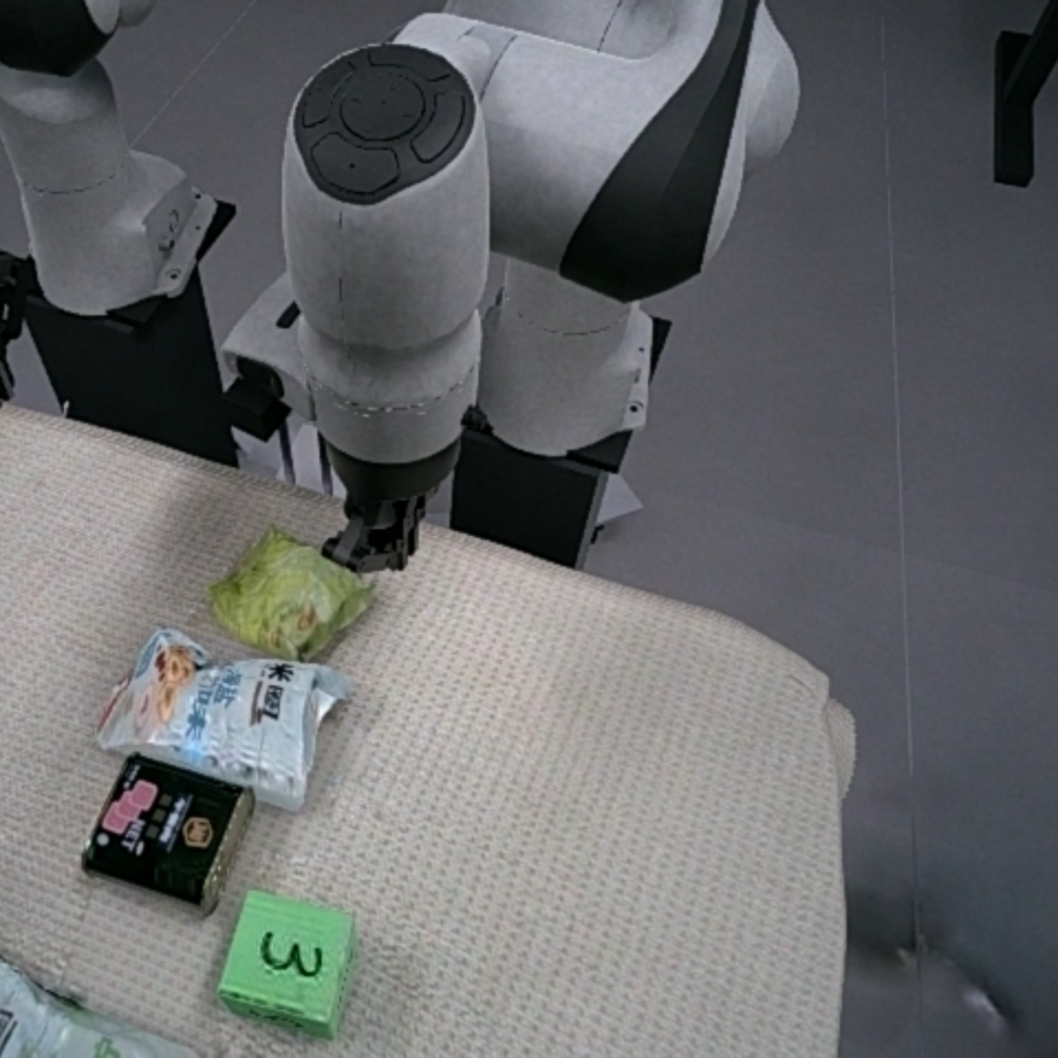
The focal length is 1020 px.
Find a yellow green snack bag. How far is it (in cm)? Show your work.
Position in the image: (252, 605)
Edges: (257, 645), (314, 549)
Apparent span = √((314 - 257)² + (645 - 549)²) = 112 px
True span ≈ 9.3 cm
Depth = focal length × true span / apparent span = 1020 × 9.3 / 112 = 84.7 cm
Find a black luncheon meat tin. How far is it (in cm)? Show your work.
Position in the image: (188, 823)
Edges: (101, 809), (237, 854)
Apparent span = √((237 - 101)² + (854 - 809)²) = 143 px
True span ≈ 10.4 cm
Depth = focal length × true span / apparent span = 1020 × 10.4 / 143 = 74.2 cm
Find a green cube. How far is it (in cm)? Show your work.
Position in the image: (263, 981)
Edges: (273, 1024), (304, 901)
Apparent span = √((304 - 273)² + (1024 - 901)²) = 127 px
True span ≈ 8.1 cm
Depth = focal length × true span / apparent span = 1020 × 8.1 / 127 = 65.1 cm
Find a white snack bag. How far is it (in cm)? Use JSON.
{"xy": [201, 728], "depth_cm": 76.0}
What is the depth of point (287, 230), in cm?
41.2
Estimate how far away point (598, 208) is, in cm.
43.0
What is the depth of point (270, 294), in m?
0.538
